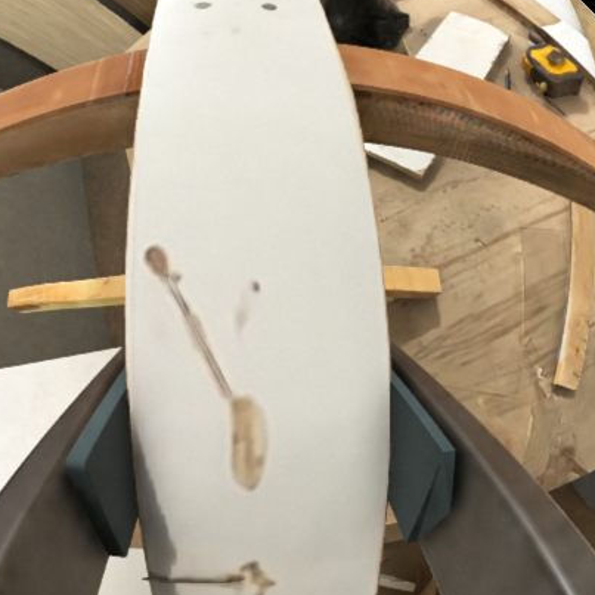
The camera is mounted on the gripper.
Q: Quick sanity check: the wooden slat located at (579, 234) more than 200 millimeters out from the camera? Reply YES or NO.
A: YES
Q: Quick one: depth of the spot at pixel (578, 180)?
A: Roughly 118 millimeters.
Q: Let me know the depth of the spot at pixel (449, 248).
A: It's about 365 millimeters away.
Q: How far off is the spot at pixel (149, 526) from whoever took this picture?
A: Close to 46 millimeters.
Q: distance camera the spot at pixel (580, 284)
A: Its depth is about 292 millimeters.
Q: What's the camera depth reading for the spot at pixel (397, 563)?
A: It's roughly 895 millimeters from the lens.
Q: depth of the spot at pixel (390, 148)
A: Estimated at 388 millimeters.
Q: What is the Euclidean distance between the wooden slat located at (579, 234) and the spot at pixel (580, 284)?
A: My estimate is 57 millimeters.
